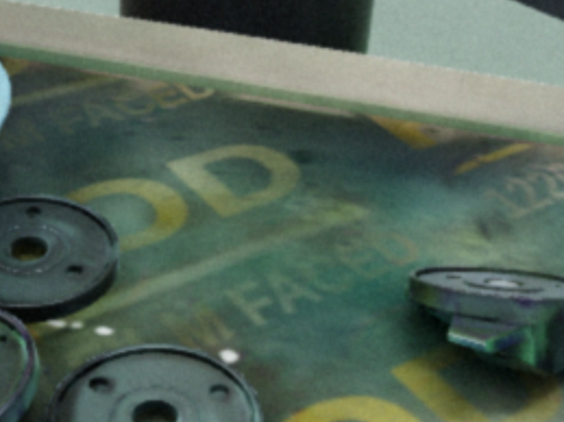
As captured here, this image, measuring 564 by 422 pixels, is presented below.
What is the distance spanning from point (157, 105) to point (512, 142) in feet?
0.362

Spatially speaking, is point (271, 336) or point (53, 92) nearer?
point (271, 336)

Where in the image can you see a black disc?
[142,381]

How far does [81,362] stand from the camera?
0.244 metres

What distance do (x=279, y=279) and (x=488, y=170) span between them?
84 millimetres

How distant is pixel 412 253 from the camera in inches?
11.26

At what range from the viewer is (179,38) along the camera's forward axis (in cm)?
36.8

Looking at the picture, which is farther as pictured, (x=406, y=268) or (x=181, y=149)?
(x=181, y=149)

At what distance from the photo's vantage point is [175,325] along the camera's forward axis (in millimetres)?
256

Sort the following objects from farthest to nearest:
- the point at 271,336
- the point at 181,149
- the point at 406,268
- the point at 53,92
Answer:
the point at 53,92 > the point at 181,149 > the point at 406,268 > the point at 271,336

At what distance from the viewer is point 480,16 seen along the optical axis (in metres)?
2.179

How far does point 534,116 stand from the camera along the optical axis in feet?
1.128

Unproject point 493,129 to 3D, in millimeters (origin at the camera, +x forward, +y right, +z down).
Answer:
(339, 65, -25)

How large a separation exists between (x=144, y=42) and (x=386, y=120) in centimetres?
8.6

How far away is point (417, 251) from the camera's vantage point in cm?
28.7

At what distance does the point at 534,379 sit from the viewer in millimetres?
250

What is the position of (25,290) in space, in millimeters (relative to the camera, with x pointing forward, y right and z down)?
(255, -59, 18)

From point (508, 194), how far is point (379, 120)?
0.051 meters
